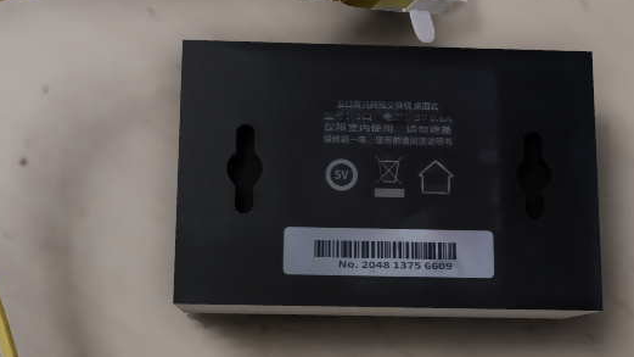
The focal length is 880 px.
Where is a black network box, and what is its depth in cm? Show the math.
Pixel: (336, 212)
Opposite edges: (177, 176), (597, 183)
Size in pixels = sqrt((597 - 177)^2 + (183 - 176)^2) = 420 px
Actual size: about 8.2 cm
Distance = focal length * actual size / size in pixels = 880 * 8.2 / 420 = 17.2 cm
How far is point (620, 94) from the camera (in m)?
0.200
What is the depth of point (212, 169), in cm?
16.9
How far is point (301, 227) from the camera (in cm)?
16.8
